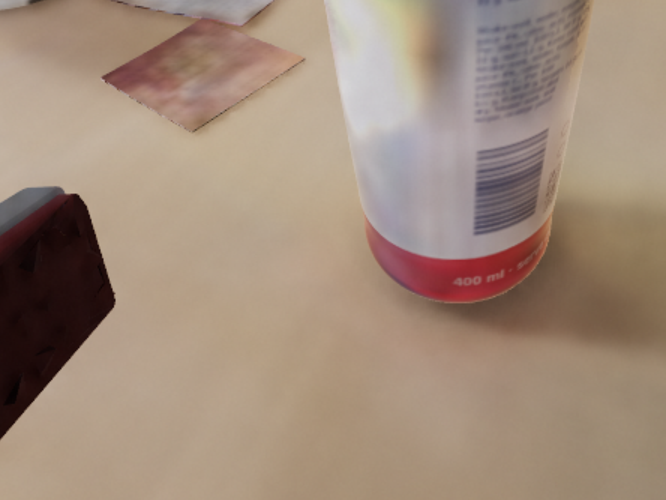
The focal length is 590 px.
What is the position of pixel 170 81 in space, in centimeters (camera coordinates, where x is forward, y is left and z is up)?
(30.0, 7.7, 8.2)

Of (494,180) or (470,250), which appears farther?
(470,250)

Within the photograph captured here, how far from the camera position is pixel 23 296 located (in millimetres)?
69

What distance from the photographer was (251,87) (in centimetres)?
28.7

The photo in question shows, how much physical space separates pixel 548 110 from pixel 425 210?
0.040 meters

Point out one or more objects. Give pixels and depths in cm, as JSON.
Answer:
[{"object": "reddish-brown square", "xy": [174, 69], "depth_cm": 30.6}, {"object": "bottle", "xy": [500, 18], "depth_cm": 10.7}]

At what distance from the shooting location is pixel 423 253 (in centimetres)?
16.6

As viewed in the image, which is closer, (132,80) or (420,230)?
(420,230)

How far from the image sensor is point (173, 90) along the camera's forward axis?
0.965ft

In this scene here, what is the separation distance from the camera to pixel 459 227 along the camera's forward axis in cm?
15.3

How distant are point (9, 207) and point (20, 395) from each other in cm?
2.1

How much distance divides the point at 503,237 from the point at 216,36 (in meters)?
0.225

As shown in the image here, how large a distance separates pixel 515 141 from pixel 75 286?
0.312 ft

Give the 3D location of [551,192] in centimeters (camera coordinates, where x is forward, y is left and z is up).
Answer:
(15.8, -6.1, 1.6)

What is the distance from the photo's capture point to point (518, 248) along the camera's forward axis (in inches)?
6.50

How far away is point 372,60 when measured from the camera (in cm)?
12.4

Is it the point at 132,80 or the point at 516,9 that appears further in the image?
the point at 132,80

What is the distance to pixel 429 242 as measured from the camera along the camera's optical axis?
0.528 feet
